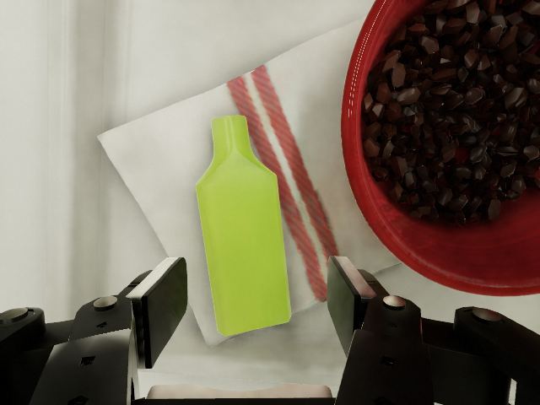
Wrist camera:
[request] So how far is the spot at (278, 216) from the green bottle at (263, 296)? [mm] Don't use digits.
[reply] Forty-four millimetres.
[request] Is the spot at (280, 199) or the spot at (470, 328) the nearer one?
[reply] The spot at (470, 328).
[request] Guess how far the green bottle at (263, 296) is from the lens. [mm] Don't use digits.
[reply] One hundred sixty-nine millimetres.
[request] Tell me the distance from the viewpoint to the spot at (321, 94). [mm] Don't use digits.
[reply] One hundred seventy-five millimetres.
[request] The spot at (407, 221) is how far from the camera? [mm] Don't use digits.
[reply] One hundred sixty-eight millimetres.
